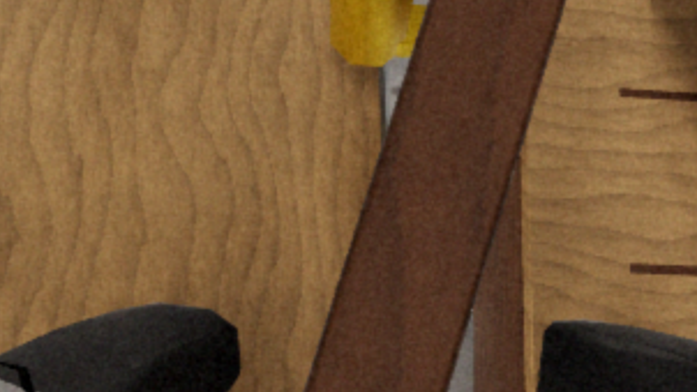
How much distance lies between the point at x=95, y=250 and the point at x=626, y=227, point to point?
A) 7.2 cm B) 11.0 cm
B
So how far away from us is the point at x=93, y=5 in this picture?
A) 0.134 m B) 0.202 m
B
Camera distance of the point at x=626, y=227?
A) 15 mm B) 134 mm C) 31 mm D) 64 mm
B
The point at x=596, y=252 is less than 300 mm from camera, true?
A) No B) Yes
B
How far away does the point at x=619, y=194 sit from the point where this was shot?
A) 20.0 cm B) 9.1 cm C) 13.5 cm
C
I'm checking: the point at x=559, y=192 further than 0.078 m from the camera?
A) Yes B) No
A
